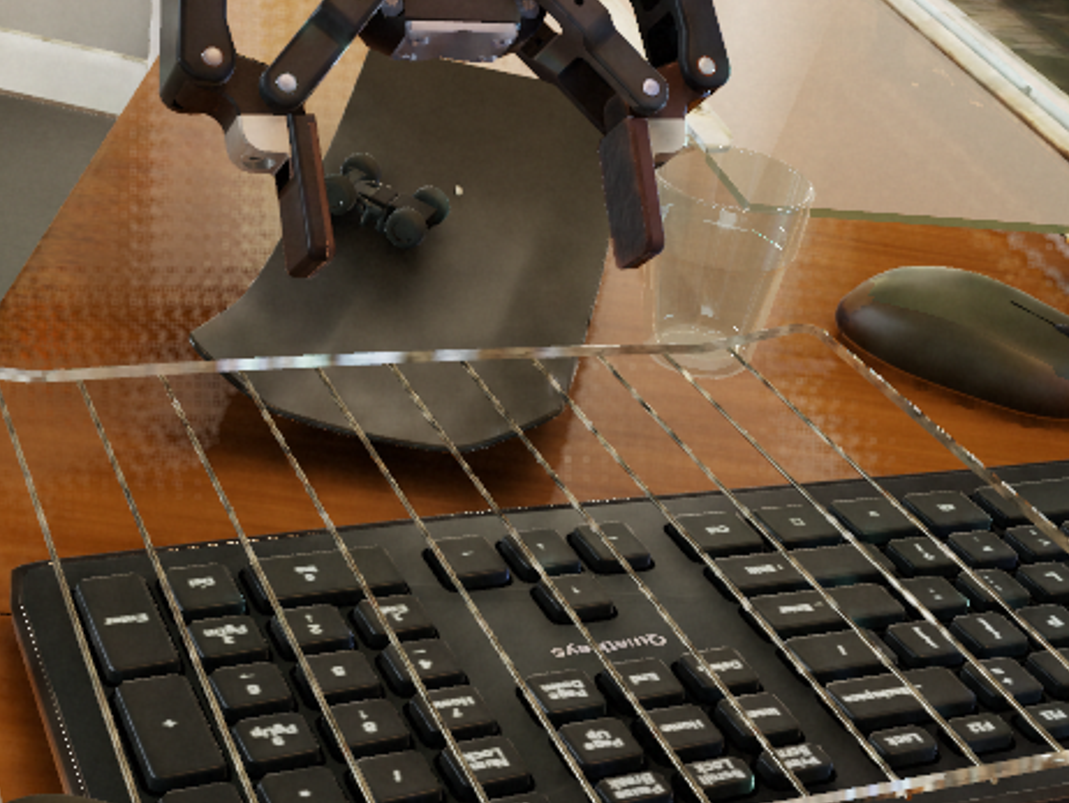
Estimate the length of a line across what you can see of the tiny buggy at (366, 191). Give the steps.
True size ≈ 3.7 cm
Edges: (329, 173), (434, 225)
Size in pixels = √((434 − 329)² + (225 − 173)²) = 117 px
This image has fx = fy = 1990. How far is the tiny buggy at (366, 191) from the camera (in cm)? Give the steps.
Depth = focal length × true size ÷ size in pixels = 1990 × 3.7 ÷ 117 = 62.9 cm
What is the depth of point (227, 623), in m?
0.435
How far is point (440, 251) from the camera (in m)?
0.657
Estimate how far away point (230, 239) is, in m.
0.646
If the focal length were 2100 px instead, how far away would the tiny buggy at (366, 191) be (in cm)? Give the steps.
Depth = focal length × true size ÷ size in pixels = 2100 × 3.7 ÷ 117 = 66.4 cm
